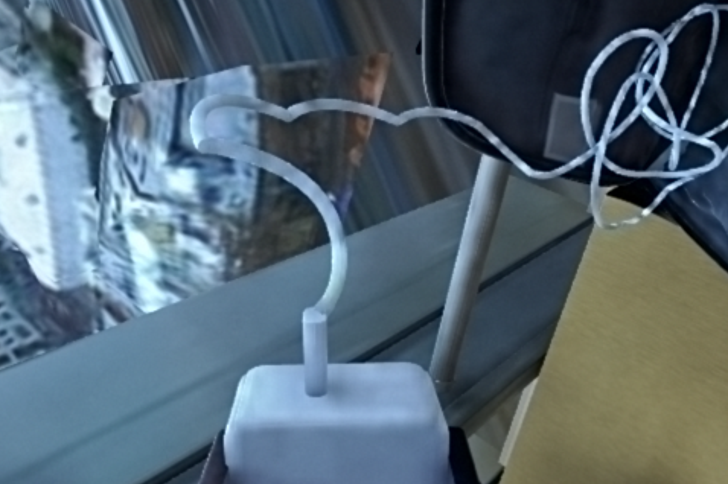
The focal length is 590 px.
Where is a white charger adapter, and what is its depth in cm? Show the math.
Position in the image: (376, 480)
Edges: (223, 452), (448, 452)
Span in pixels = 448 - 223 = 225 px
True span: about 5.4 cm
Distance from the camera = focal length * true span / span in pixels = 590 * 5.4 / 225 = 14.2 cm
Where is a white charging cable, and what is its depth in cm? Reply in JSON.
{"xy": [297, 110], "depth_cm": 19.6}
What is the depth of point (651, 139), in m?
0.575
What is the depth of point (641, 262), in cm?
79.9
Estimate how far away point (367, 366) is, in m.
0.163
